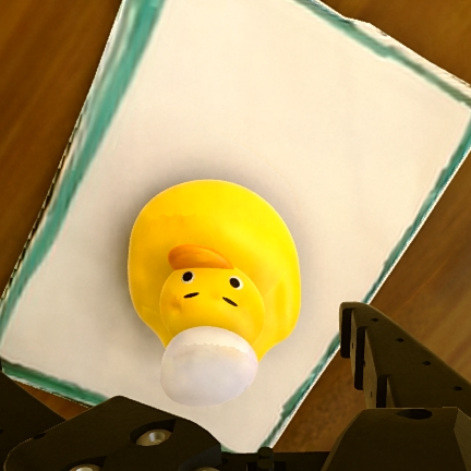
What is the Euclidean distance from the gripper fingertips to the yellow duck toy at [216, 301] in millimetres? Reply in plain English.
I estimate 28 mm.
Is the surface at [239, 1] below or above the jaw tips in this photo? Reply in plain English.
In the photo, the surface at [239, 1] is above the jaw tips.
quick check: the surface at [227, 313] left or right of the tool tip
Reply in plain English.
From what I can see, left.
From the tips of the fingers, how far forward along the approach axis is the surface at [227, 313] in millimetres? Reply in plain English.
Around 21 mm to go.
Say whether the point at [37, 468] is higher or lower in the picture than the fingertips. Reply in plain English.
In the picture, the point at [37, 468] appears lower than the fingertips.
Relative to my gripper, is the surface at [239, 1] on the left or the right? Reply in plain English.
From what I can see, left.
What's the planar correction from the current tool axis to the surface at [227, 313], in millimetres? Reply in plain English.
Move the gripper 12 mm left and 11 mm down.
